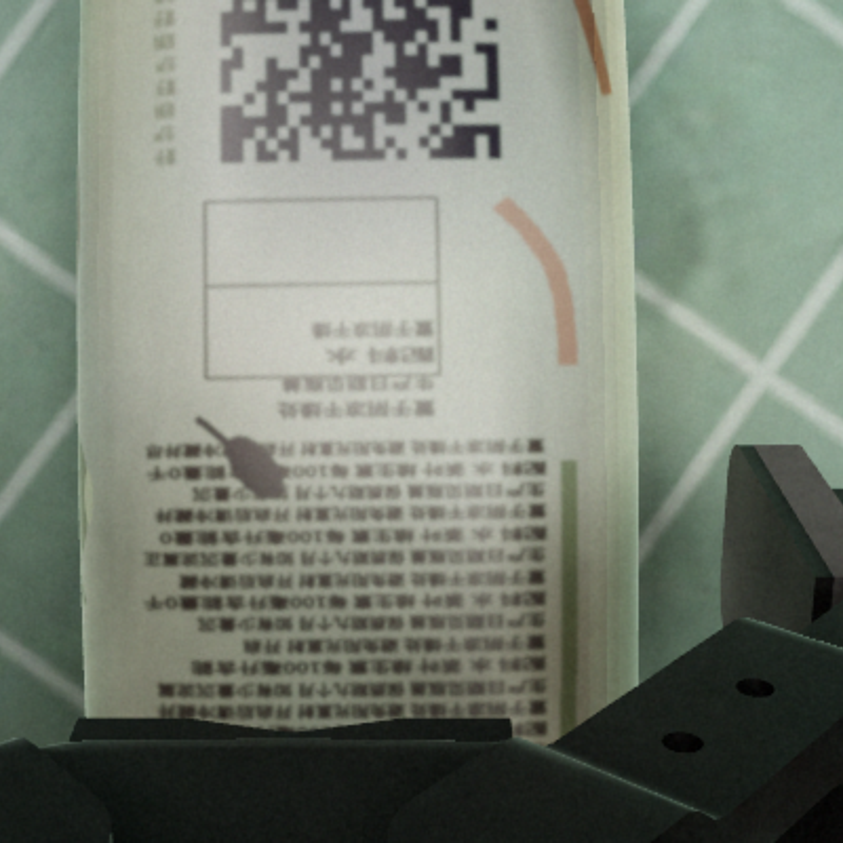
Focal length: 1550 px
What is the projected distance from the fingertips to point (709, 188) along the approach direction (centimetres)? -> 5.9 centimetres
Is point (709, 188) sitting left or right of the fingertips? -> right
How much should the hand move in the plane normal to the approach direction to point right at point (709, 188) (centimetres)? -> 5.1 centimetres right; 2.6 centimetres up
